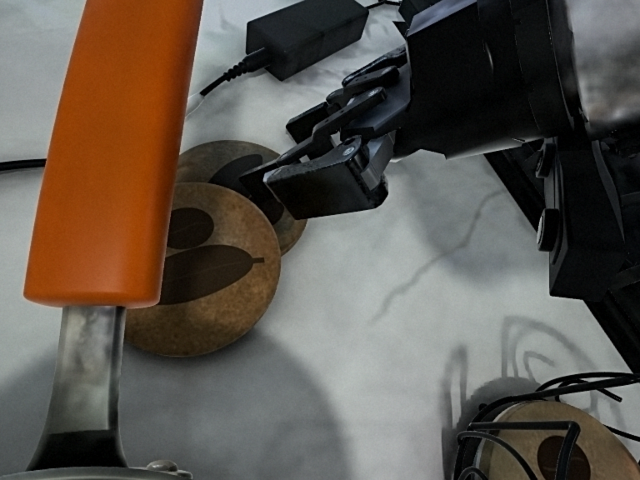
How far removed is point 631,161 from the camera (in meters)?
0.428

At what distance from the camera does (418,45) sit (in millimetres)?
152

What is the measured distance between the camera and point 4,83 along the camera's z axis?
0.257 m

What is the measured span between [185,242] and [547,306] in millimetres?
254

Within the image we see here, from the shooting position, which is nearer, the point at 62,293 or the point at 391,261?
the point at 62,293

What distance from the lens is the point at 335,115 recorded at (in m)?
0.190

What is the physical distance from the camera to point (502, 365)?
0.232 meters

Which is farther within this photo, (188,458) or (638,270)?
(638,270)

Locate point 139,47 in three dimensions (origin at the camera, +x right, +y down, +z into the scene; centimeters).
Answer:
(-4.6, -4.9, 9.5)

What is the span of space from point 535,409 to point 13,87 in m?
0.384

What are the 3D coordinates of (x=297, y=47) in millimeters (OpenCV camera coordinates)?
(-18, -161, 305)

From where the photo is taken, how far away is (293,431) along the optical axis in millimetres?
188

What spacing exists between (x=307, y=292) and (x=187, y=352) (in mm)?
76

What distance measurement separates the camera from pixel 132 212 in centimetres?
8.6

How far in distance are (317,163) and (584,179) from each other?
11.5 centimetres

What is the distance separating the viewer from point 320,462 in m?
0.183

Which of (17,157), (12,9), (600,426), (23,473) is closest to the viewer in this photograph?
(23,473)
